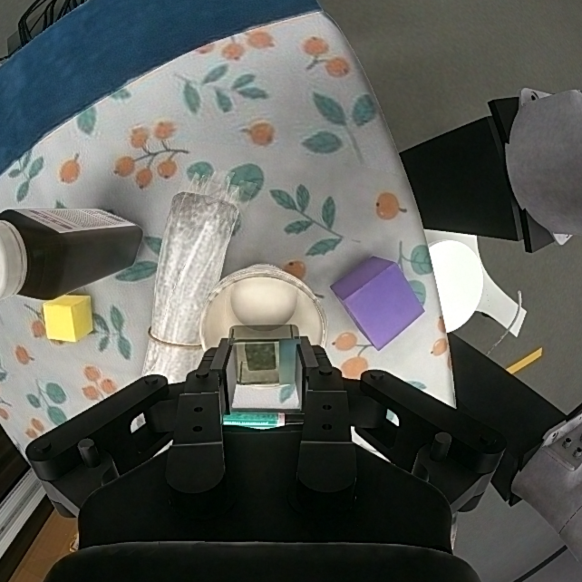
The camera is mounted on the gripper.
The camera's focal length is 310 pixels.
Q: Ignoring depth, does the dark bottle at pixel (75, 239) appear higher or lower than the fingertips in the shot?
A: Higher
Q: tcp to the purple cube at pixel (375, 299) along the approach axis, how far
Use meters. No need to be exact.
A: 0.08
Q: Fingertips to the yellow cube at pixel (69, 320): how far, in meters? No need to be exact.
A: 0.20
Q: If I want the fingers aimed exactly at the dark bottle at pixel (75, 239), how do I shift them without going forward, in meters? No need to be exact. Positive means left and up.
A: (0.11, 0.06)
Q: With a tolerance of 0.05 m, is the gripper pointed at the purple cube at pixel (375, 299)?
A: No
